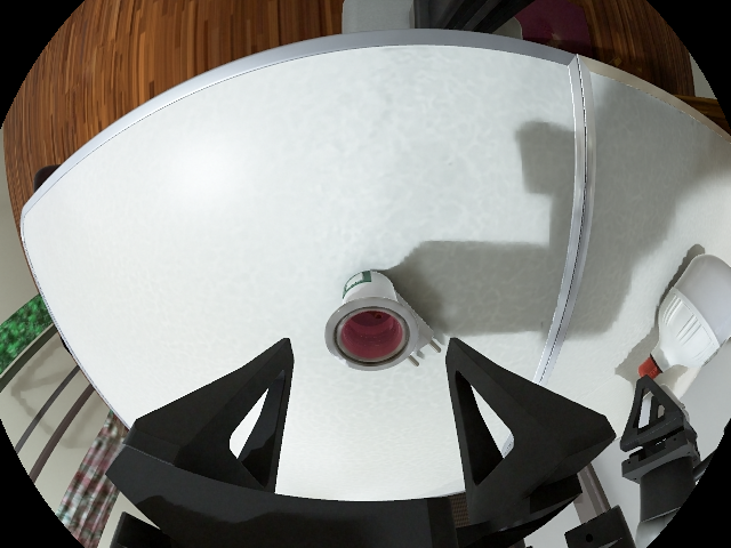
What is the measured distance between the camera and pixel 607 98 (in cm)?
10.8

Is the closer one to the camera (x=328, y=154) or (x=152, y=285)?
(x=328, y=154)

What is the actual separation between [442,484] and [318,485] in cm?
19.5

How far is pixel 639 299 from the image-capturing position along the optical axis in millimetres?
176

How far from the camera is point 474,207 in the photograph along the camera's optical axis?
149mm

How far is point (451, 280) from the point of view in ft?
0.556

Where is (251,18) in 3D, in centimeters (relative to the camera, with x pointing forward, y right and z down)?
(53.6, -36.5, -82.0)

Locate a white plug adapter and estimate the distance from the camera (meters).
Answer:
[392, 331], 0.148 meters

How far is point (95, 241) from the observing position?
0.149 meters

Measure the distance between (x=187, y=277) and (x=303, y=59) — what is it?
16.0 centimetres

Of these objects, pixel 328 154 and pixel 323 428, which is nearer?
pixel 328 154

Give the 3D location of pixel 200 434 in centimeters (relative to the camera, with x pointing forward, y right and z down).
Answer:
(4.4, -3.6, 3.5)

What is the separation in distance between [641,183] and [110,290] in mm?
471

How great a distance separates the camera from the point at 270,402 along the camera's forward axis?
0.094 m

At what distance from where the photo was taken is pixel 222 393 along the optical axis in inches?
2.40

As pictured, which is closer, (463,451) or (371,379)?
(463,451)

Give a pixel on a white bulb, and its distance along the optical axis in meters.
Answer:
(667, 317), 0.148 meters

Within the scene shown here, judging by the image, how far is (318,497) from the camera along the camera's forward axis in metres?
0.344

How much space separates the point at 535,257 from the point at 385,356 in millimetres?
124
